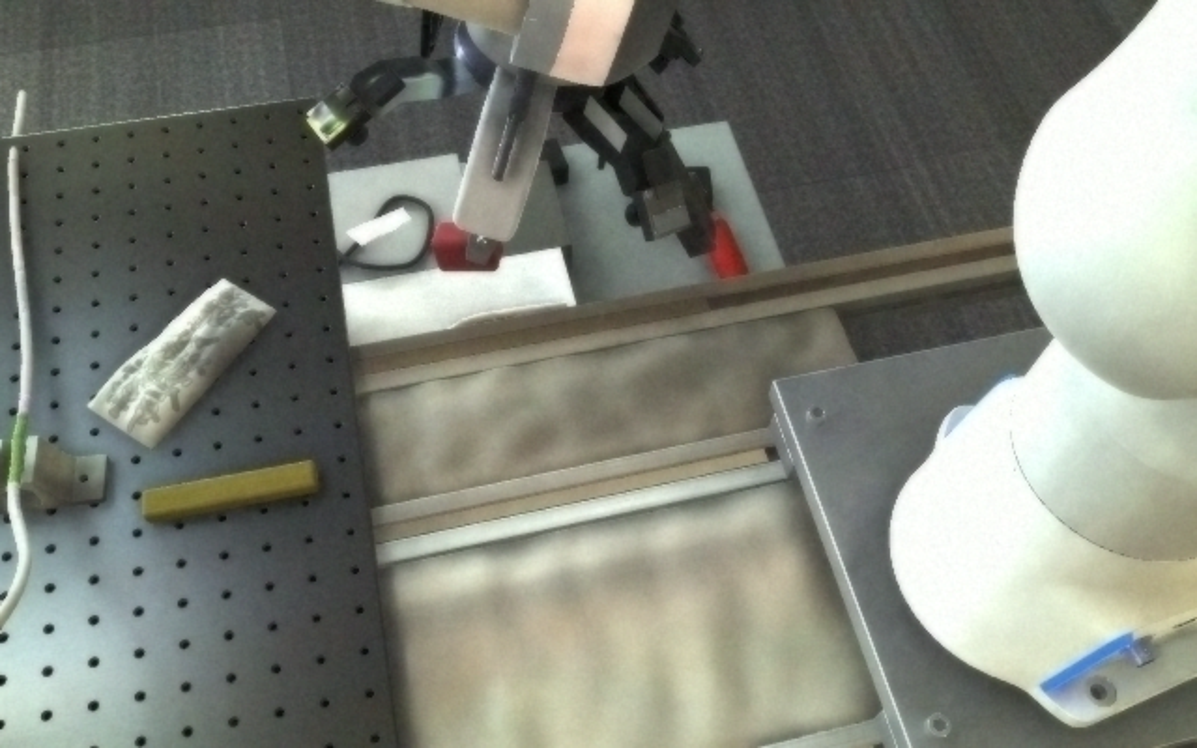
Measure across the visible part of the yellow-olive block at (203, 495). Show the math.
Actual size ≈ 10.6 cm
Edges: (142, 507), (317, 475)
Size in the image = √((317 − 142)² + (507 − 475)²) = 178 px
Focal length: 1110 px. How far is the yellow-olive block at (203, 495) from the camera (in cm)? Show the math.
Distance = focal length × actual size ÷ size in the image = 1110 × 10.6 ÷ 178 = 66.1 cm
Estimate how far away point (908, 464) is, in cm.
69.4
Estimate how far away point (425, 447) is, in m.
0.737
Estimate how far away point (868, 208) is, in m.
1.865
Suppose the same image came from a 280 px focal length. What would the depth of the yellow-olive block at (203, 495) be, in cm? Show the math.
Distance = focal length × actual size ÷ size in the image = 280 × 10.6 ÷ 178 = 16.7 cm
